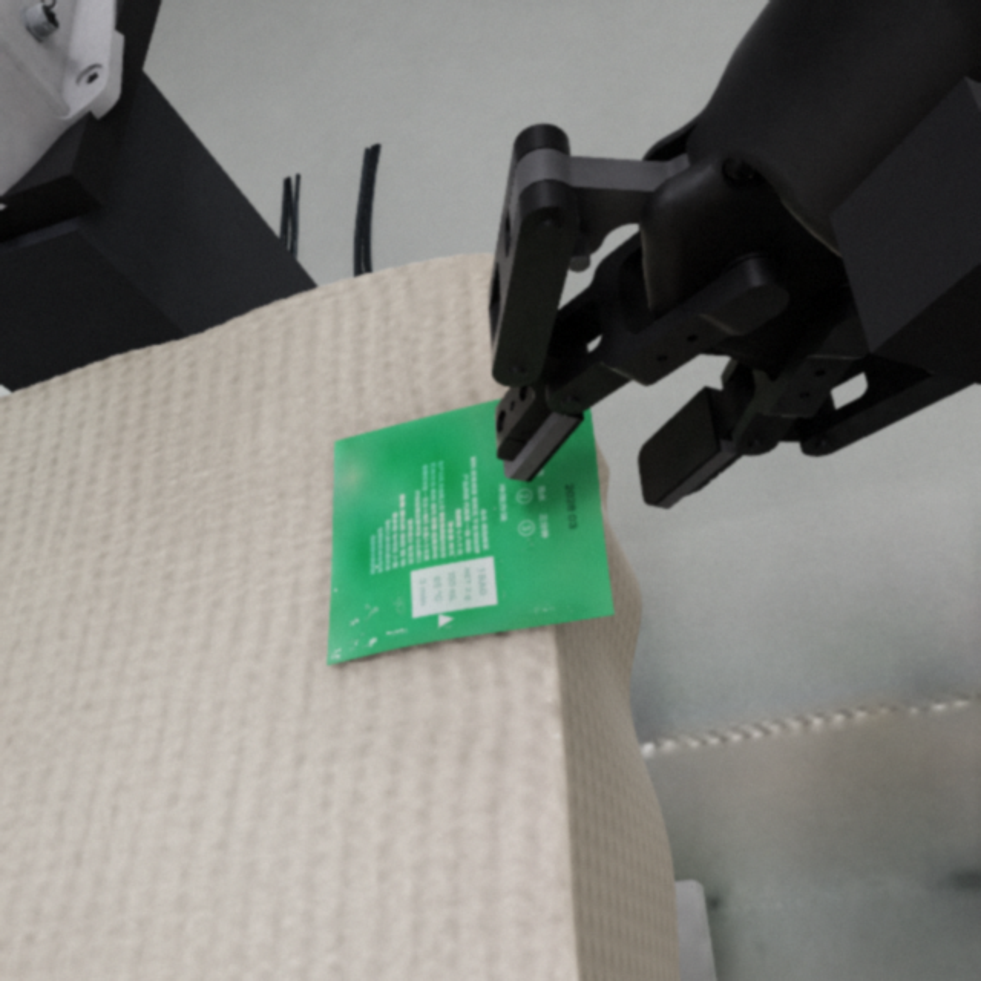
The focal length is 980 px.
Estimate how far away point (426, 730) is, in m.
0.290
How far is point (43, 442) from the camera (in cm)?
42.3
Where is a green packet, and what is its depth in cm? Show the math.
Position in the image: (483, 551)
Endpoints: (332, 546), (600, 499)
Size in pixels = √((600 − 332)² + (546 − 499)²) = 272 px
Physical size ≈ 9.3 cm
Depth = focal length × physical size / size in pixels = 980 × 9.3 / 272 = 33.5 cm
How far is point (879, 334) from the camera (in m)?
0.128
